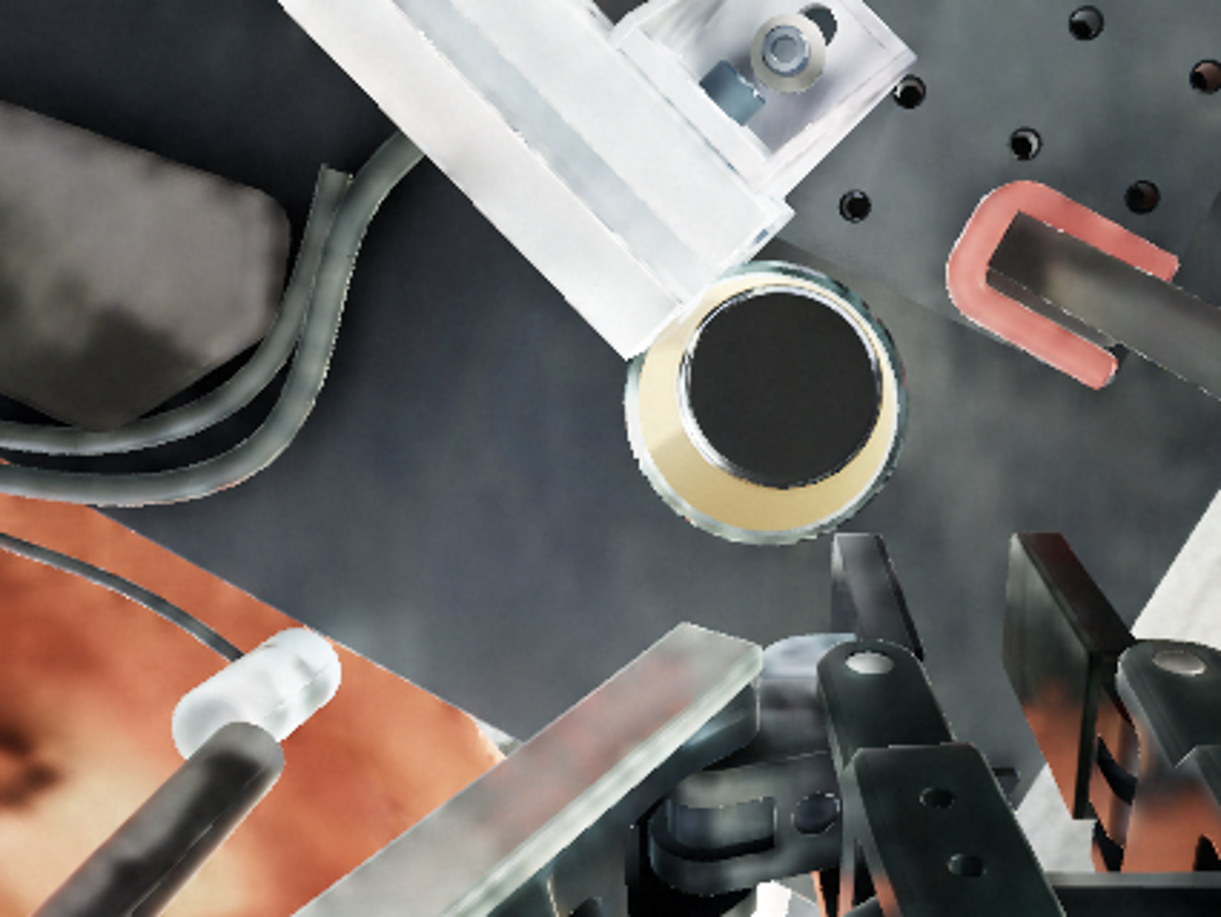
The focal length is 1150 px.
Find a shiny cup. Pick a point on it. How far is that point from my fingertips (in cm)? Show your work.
Where the fingertips would meet: pixel (943, 596), depth: about 17.0 cm
Shiny cup: pixel (715, 408), depth: about 26.3 cm
Ahead = object depth - fingertip depth = 26.3 - 17.0 = 9.3 cm
Right of the fingertips: about -3.1 cm
Down from the fingertips: about -3.2 cm
Straight-line distance = sqrt(ahead^2 + right^2 + down^2) = sqrt(9.3^2 + (-3.1)^2 + (-3.2)^2) = 10.3 cm
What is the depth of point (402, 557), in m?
0.289
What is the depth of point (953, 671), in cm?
26.8
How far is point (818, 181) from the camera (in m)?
0.240
